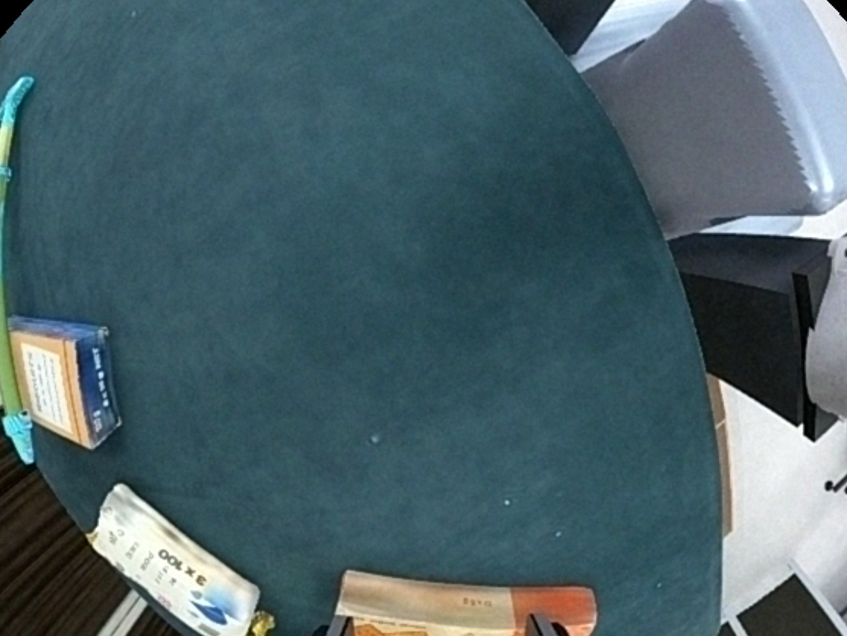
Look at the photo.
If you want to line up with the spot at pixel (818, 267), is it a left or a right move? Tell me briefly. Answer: Going by the photo, right.
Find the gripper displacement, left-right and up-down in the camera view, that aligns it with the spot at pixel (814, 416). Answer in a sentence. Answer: Shift 35.0 cm to the right and 7.2 cm up.
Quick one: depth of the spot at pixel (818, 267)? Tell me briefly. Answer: Close to 17.2 cm.
